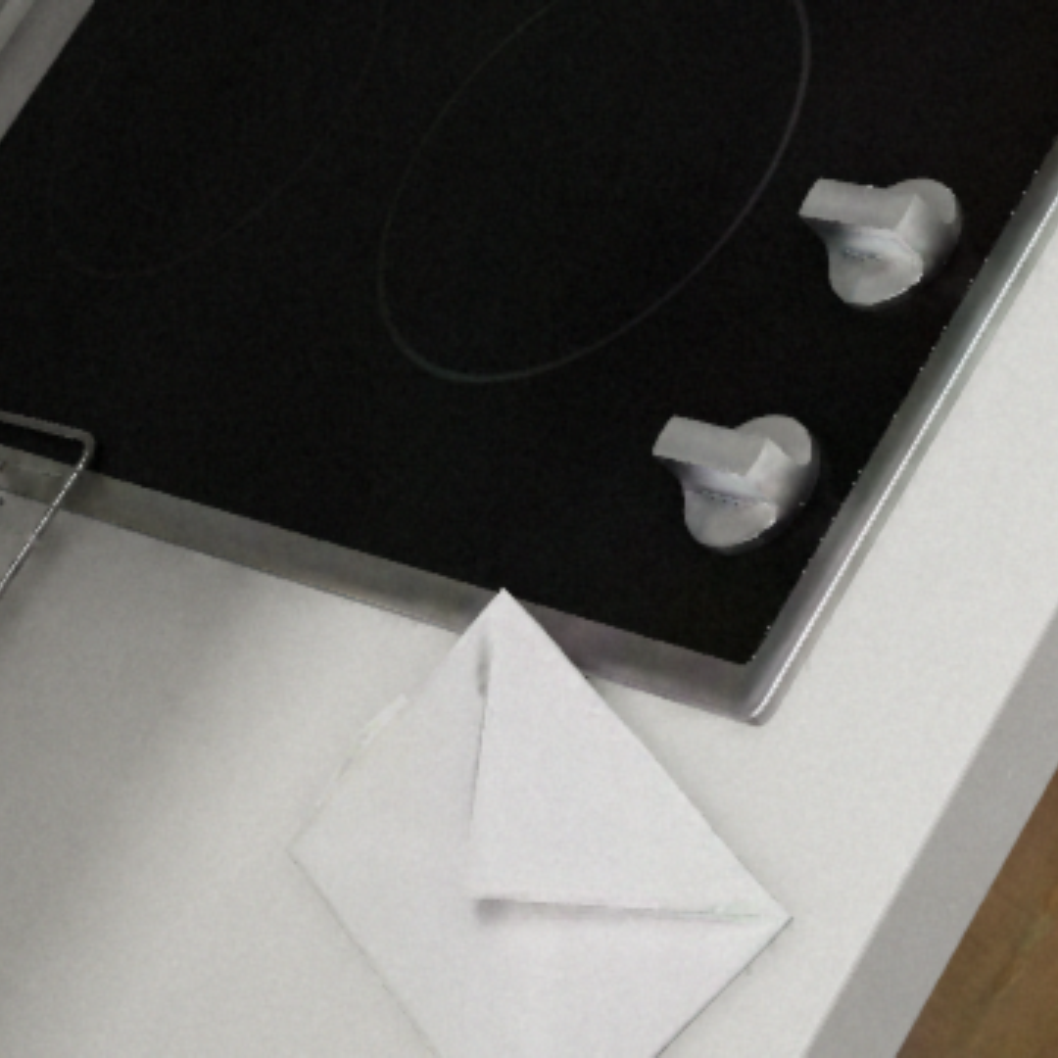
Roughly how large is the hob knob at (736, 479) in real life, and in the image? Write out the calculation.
Actual span ≈ 3.3 cm
Edge pixels: (735, 429), (739, 554)
Span in the image = √((739 − 735)² + (554 − 429)²) = 125 px
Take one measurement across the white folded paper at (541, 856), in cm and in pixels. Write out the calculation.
Actual span ≈ 9.4 cm
Edge pixels: (388, 992), (654, 757)
Span in the image = √((654 − 388)² + (992 − 757)²) = 355 px
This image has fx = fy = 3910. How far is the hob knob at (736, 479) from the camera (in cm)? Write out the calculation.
Distance = focal length × actual span ÷ span in the image = 3910 × 3.3 ÷ 125 = 103.2 cm
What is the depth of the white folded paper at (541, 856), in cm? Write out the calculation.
Distance = focal length × actual span ÷ span in the image = 3910 × 9.4 ÷ 355 = 103.5 cm
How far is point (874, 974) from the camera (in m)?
0.925
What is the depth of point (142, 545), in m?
1.183
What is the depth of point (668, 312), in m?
1.085
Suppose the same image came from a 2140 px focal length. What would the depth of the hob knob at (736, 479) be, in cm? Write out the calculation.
Distance = focal length × actual span ÷ span in the image = 2140 × 3.3 ÷ 125 = 56.5 cm
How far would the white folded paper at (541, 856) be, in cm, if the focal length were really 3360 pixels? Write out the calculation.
Distance = focal length × actual span ÷ span in the image = 3360 × 9.4 ÷ 355 = 89.0 cm
